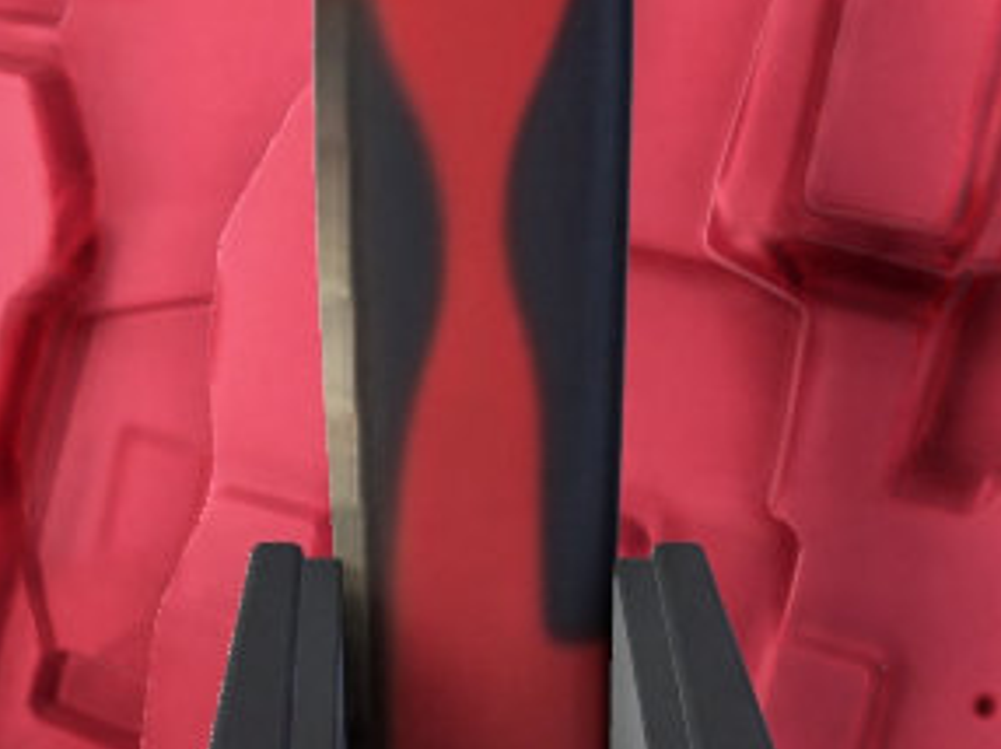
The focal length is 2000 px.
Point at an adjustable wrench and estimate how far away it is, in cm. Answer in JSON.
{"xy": [484, 320], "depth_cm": 15.4}
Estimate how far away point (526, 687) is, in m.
0.157
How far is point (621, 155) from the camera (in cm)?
15.5
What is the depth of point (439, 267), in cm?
15.4
